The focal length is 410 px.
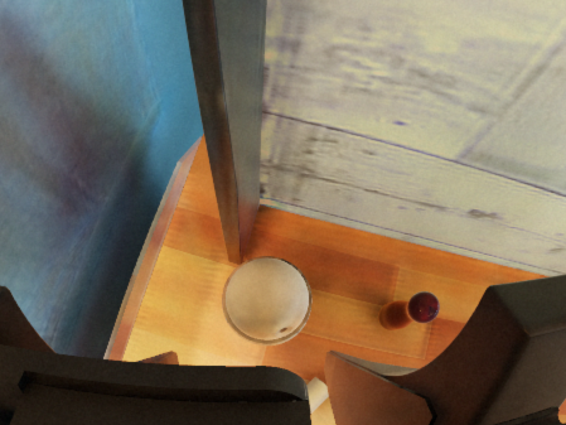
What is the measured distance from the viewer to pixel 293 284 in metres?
0.20

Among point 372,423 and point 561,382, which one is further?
point 372,423

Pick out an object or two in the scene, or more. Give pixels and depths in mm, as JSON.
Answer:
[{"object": "wooden ball", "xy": [279, 303], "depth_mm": 189}, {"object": "dark red wooden pin", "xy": [421, 310], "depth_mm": 200}]

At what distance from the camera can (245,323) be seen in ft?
0.63

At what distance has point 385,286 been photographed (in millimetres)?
274

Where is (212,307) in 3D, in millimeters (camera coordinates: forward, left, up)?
(264, 46, -63)

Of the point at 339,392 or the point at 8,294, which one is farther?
the point at 339,392

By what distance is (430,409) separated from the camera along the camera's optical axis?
6.6 cm

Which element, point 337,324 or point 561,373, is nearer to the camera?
point 561,373

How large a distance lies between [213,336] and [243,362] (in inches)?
1.03

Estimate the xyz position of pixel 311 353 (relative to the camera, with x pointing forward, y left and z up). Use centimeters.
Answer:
(25.8, -1.9, -9.2)

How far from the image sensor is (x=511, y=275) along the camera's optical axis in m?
0.28

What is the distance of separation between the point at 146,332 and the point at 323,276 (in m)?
0.12

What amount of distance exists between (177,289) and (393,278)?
14.8 centimetres

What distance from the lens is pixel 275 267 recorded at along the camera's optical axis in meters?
0.20

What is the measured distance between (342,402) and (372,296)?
0.15m

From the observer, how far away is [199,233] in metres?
0.28

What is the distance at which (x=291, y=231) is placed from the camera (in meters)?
0.28
